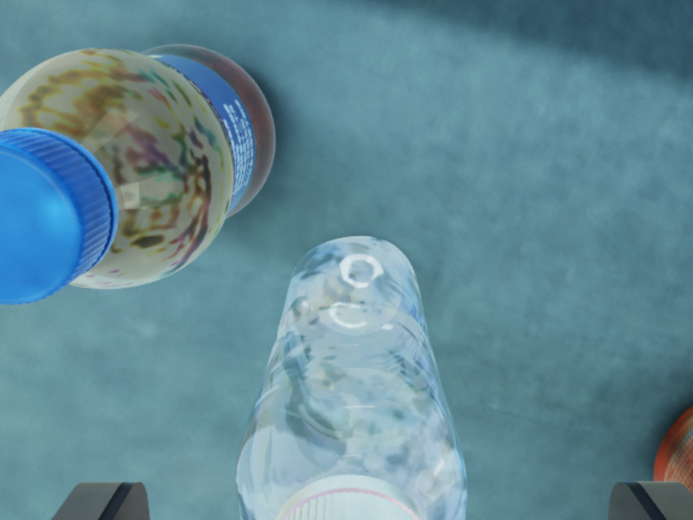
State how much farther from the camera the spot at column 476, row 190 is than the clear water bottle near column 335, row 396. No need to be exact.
13 cm

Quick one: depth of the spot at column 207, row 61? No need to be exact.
22 cm

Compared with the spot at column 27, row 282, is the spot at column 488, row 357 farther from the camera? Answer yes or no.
yes

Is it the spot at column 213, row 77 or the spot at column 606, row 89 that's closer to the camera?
the spot at column 213, row 77

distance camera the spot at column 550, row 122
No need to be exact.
27 cm

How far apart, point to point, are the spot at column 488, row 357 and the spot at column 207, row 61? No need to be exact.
17 cm

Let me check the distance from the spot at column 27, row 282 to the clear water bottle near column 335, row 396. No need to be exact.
6 cm

